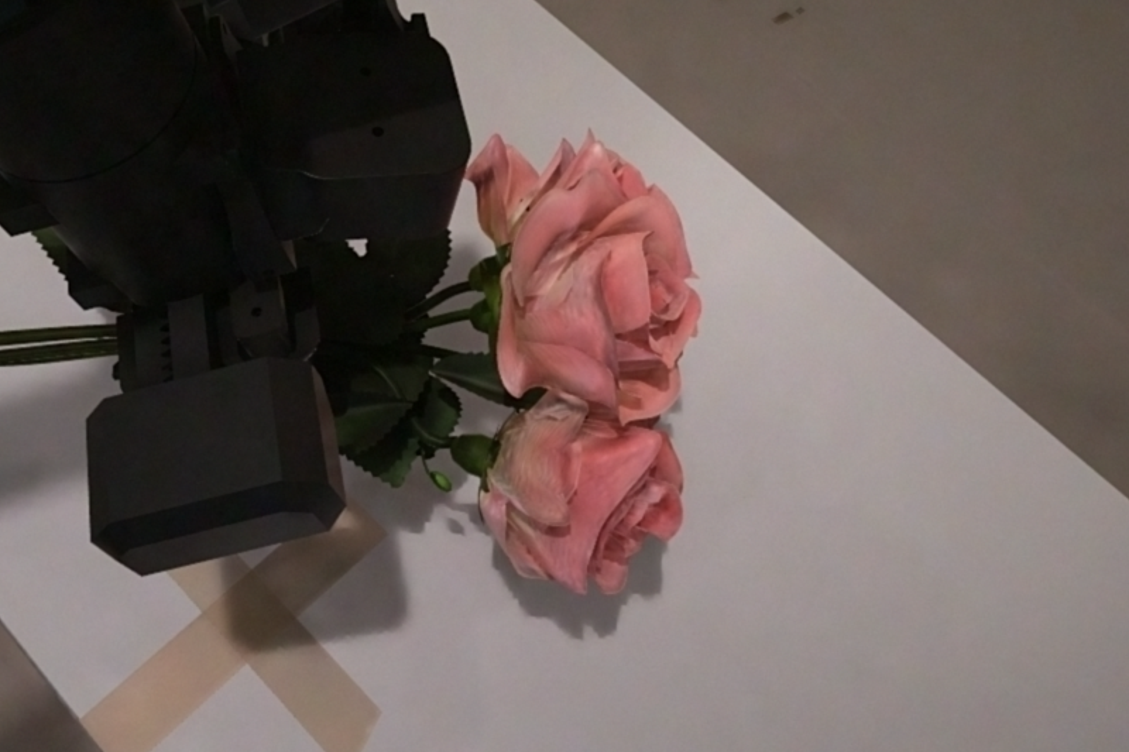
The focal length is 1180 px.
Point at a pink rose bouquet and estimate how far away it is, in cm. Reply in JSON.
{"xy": [570, 285], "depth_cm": 36.0}
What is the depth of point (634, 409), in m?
0.375
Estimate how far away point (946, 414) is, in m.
0.541
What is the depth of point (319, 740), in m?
0.421
